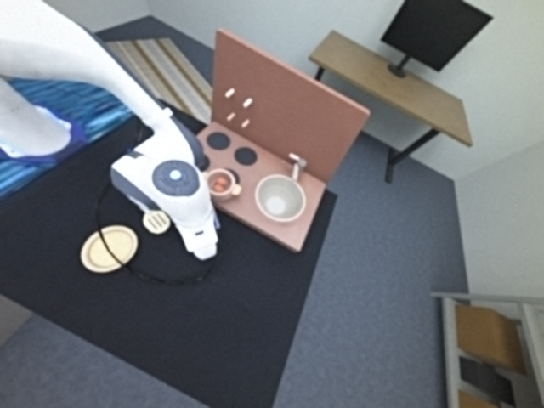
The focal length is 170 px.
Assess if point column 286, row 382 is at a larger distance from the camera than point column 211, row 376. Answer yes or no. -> yes
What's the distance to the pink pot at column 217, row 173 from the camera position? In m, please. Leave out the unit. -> 0.576
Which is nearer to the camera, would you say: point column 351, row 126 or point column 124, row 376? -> point column 351, row 126
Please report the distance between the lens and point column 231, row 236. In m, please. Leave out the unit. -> 0.593
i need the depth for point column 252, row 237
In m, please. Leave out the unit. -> 0.609
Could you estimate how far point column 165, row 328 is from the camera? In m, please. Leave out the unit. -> 0.451
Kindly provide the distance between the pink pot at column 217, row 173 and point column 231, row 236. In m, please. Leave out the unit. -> 0.227
